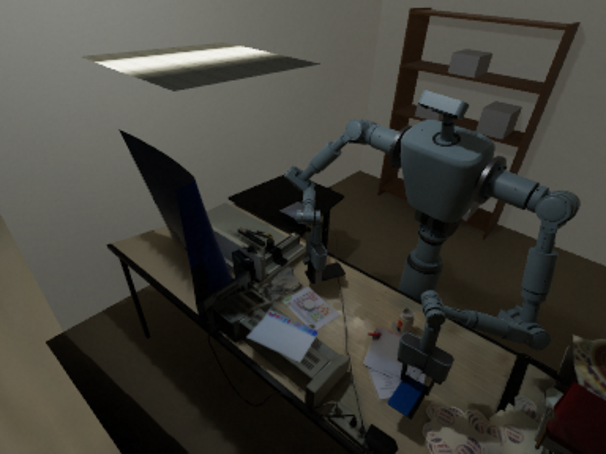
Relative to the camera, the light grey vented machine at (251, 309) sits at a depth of 1.39 m.
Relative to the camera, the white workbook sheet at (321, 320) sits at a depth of 1.49 m.
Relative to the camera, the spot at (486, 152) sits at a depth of 1.12 m.
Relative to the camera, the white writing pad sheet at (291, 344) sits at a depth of 1.26 m.
